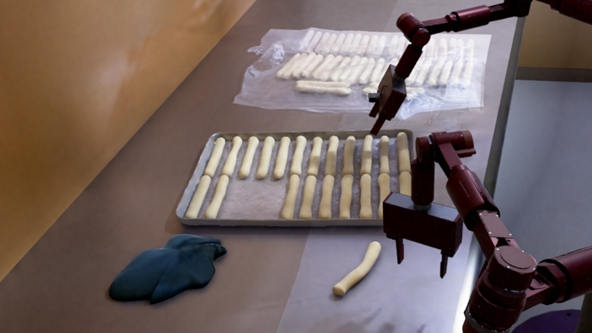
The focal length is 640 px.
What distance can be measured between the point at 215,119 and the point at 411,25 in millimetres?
820

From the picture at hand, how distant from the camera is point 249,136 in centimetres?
211.4

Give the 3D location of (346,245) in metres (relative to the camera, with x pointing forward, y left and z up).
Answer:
(1.642, -0.129, -0.203)

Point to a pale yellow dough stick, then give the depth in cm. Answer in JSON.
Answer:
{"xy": [347, 281], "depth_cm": 149.9}

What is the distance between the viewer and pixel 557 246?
2.819m

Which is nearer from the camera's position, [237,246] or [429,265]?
[429,265]

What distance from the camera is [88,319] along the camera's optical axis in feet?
4.950

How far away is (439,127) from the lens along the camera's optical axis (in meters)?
2.088

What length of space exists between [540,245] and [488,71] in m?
0.905

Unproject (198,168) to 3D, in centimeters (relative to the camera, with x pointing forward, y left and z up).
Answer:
(196.5, 29.9, -0.6)

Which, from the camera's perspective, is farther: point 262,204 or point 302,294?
point 262,204

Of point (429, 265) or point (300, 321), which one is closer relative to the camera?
point (300, 321)

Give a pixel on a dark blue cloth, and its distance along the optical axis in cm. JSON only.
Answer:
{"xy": [191, 272], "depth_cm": 156.8}

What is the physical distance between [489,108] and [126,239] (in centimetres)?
124.5

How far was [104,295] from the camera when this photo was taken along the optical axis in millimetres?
1573

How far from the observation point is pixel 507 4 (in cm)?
187.4

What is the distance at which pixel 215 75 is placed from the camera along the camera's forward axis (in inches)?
102.28

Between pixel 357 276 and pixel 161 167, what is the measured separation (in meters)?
0.823

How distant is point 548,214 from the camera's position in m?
3.009
